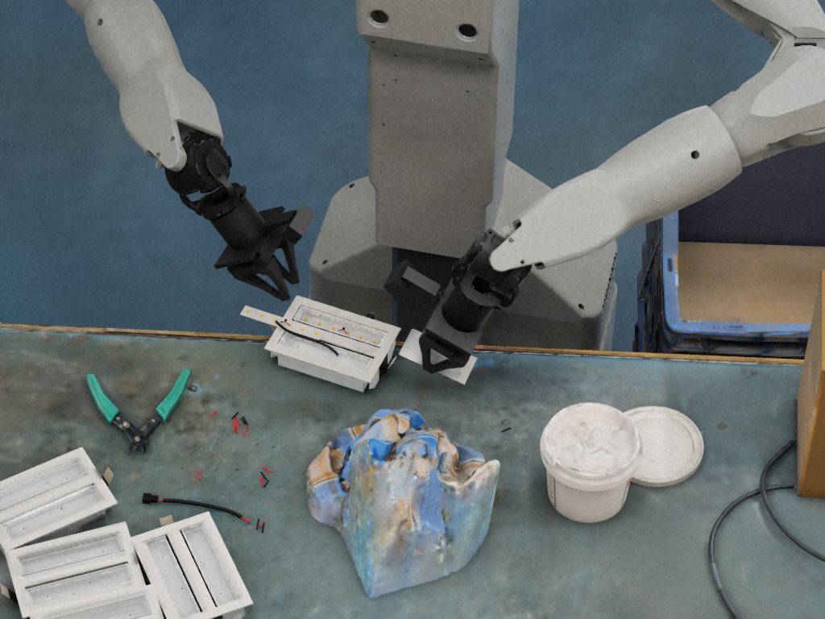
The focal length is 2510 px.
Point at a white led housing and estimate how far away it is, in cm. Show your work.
Pixel: (356, 356)
Edge pixels: (320, 378), (342, 309)
Size in the image = √((342 − 320)² + (378 − 309)²) = 72 px
Real size ≈ 10.2 cm
Depth = focal length × real size ÷ size in the image = 2510 × 10.2 ÷ 72 = 355.6 cm
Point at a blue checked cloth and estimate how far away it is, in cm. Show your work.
Pixel: (371, 489)
Edge pixels: (361, 424), (460, 568)
Size in the image = √((460 − 361)² + (568 − 424)²) = 175 px
Real size ≈ 22.5 cm
Depth = focal length × real size ÷ size in the image = 2510 × 22.5 ÷ 175 = 322.7 cm
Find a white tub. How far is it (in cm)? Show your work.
Pixel: (592, 469)
Edge pixels: (583, 403), (604, 519)
Size in the image = √((604 − 583)² + (519 − 403)²) = 118 px
Real size ≈ 14.9 cm
Depth = focal length × real size ÷ size in the image = 2510 × 14.9 ÷ 118 = 316.9 cm
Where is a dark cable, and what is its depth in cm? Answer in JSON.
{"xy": [728, 604], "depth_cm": 306.7}
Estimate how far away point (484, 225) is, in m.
3.659
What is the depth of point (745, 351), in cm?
343.1
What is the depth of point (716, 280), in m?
3.775
